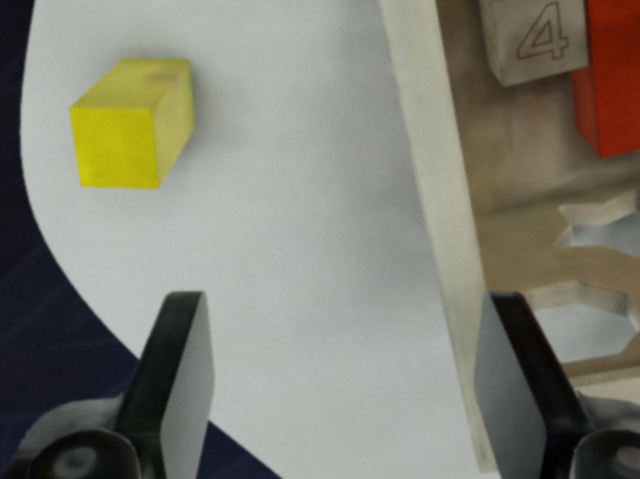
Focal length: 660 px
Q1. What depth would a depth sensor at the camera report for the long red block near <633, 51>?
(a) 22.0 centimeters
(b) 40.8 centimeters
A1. a

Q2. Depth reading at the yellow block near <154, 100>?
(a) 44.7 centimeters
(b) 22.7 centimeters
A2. b

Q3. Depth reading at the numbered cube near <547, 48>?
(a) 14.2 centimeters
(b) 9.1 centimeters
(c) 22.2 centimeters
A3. c

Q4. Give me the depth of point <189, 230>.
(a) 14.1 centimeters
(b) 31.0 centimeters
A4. b

